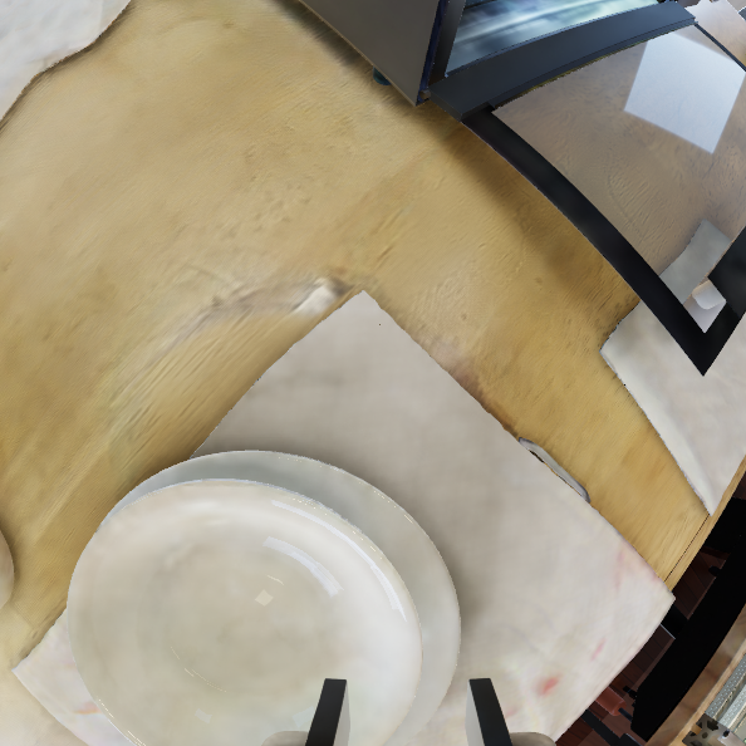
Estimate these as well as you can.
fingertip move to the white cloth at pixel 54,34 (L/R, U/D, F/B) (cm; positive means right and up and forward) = (-20.4, +31.1, +2.1)
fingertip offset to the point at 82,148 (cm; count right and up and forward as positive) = (-16.2, +22.4, +3.8)
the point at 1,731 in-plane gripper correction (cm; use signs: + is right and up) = (-23.9, -9.7)
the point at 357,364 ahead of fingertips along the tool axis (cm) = 6.8
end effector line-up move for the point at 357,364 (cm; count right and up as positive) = (-2.1, +11.3)
